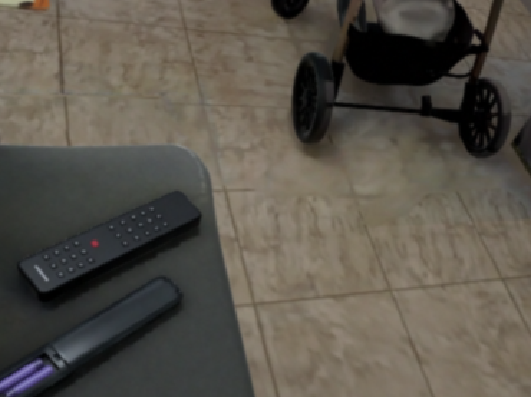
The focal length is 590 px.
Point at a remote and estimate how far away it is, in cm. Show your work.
Position in the image: (155, 227)
Endpoints: (26, 285), (192, 202)
Apparent size = √((192 - 26)² + (285 - 202)²) = 186 px
True size ≈ 20.1 cm
Depth = focal length · true size / apparent size = 590 · 20.1 / 186 = 63.8 cm
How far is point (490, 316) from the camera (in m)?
1.588
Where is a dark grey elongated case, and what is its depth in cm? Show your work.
Position in the image: (132, 310)
Endpoints: (73, 327), (95, 361)
Apparent size = √((95 - 73)² + (361 - 327)²) = 40 px
True size ≈ 4.0 cm
Depth = focal length · true size / apparent size = 590 · 4.0 / 40 = 59.0 cm
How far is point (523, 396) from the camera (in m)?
1.464
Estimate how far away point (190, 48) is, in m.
1.858
